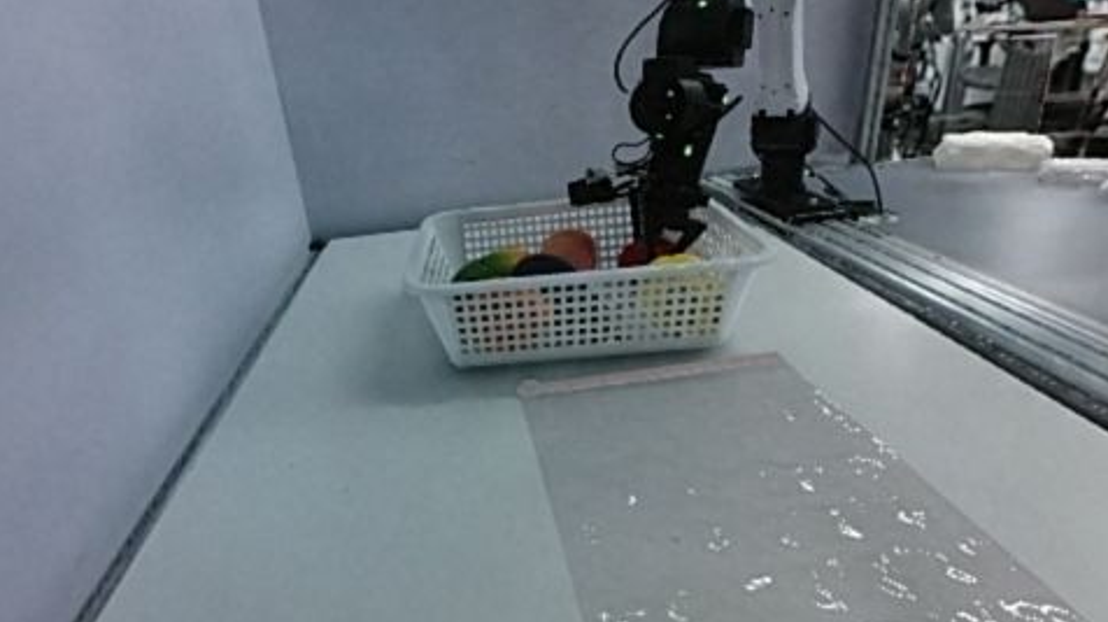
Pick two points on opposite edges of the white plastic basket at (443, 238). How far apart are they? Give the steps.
Physical span ≈ 32.1 cm
Edges: (407, 292), (772, 262)
Span in pixels = √((772 - 407)² + (292 - 262)²) = 366 px
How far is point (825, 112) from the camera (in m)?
1.083
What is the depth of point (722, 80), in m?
1.046
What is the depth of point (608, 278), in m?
0.507
